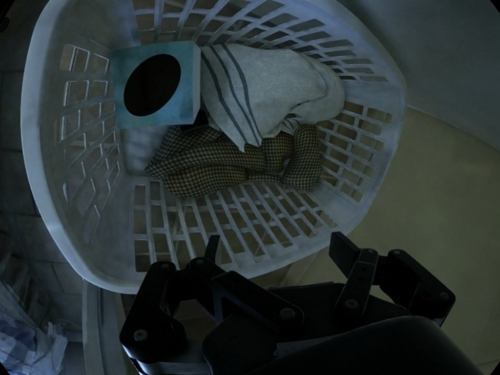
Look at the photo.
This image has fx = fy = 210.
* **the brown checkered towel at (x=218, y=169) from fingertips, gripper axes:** 0.075m left, 0.030m up, 0.284m forward
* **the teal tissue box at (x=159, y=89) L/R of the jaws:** left
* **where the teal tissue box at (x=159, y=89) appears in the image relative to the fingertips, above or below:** above
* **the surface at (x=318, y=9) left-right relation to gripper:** right
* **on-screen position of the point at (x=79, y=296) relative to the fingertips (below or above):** below
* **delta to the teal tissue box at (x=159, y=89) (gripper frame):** 0.181m left, 0.191m up, 0.219m forward
